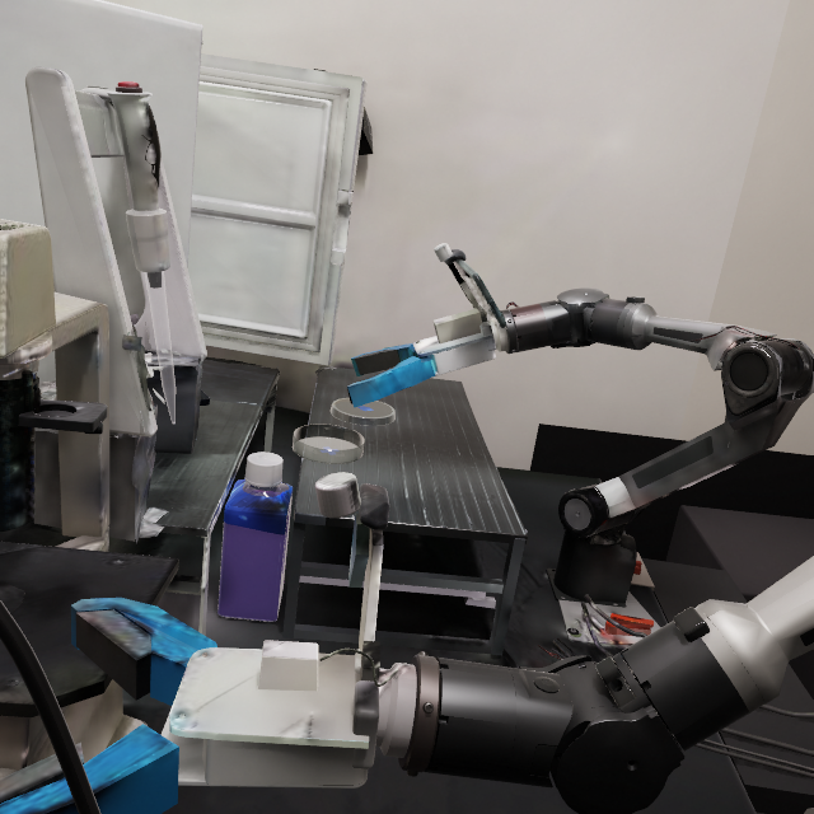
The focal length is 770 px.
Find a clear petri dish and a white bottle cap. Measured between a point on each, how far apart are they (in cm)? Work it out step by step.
Clear petri dish: at (326, 447), depth ≈ 97.8 cm
White bottle cap: at (270, 467), depth ≈ 82.5 cm
Gap in the image plane ≈ 4.6 cm
Depth gap = 97.8 − 82.5 = 15.3 cm
Straight-line distance = √(gap in the image plane² + depth gap²) = √(4.6² + 15.3²) = 16.0 cm
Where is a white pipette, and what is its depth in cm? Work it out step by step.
Pixel: (155, 247)
Edge pixels: (115, 90), (170, 264)
Size in pixels = √((170 − 115)² + (264 − 90)²) = 182 px
True size ≈ 16.0 cm
Distance from the camera = focal length × true size / size in pixels = 770 × 16.0 / 182 = 67.7 cm
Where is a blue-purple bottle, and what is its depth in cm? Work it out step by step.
Pixel: (271, 508)
Edge pixels: (247, 619), (259, 487)
Size in pixels = √((259 − 247)² + (619 − 487)²) = 133 px
True size ≈ 15.5 cm
Distance from the camera = focal length × true size / size in pixels = 770 × 15.5 / 133 = 89.7 cm
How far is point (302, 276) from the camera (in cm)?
118.9
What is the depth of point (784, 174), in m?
1.295
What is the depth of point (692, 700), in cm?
38.4
